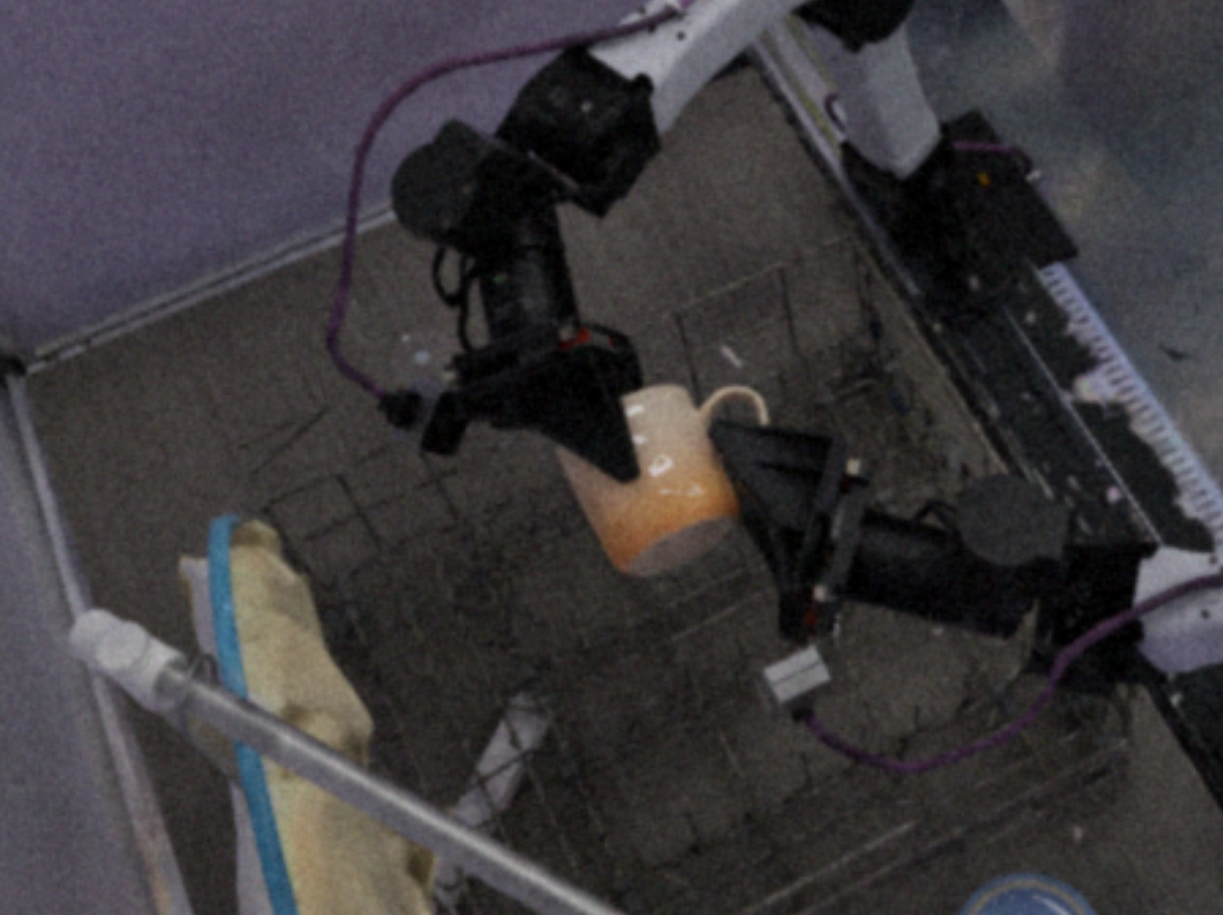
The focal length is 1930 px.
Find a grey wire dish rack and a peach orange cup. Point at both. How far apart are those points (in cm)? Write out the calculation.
Grey wire dish rack: pixel (339, 614), depth ~ 150.5 cm
Peach orange cup: pixel (674, 437), depth ~ 116.1 cm
Gap in the image plane ~ 33.0 cm
Depth gap = 150.5 - 116.1 = 34.4 cm
Straight-line distance = sqrt(gap in the image plane**2 + depth gap**2) = sqrt(33.0**2 + 34.4**2) = 47.7 cm
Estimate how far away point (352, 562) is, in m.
1.571
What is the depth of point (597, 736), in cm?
147.7
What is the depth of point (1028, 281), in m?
1.658
